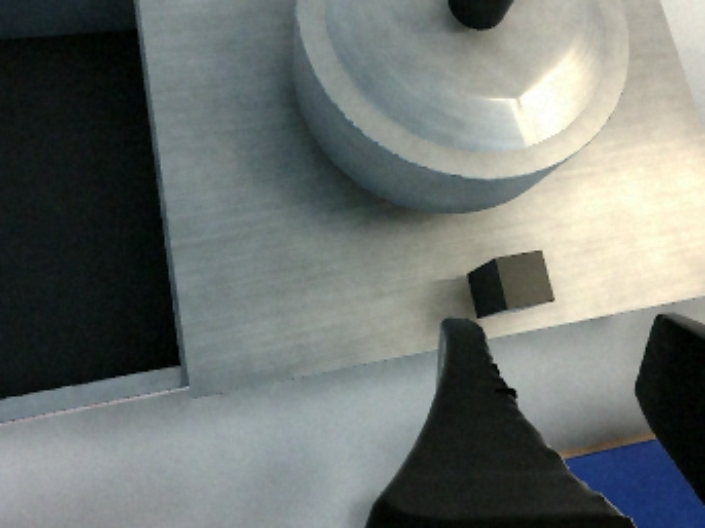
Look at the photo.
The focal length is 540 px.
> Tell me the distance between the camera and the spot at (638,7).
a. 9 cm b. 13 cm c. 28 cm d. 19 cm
d.
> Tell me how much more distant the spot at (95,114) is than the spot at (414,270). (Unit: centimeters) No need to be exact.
3 cm
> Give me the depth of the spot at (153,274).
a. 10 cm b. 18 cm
b.
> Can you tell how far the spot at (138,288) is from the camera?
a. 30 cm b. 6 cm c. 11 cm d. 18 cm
d.
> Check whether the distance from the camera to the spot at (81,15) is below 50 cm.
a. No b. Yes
b.
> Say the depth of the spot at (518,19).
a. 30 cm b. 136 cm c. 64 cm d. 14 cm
d.
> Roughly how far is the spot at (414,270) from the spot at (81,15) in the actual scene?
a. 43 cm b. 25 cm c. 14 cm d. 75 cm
c.
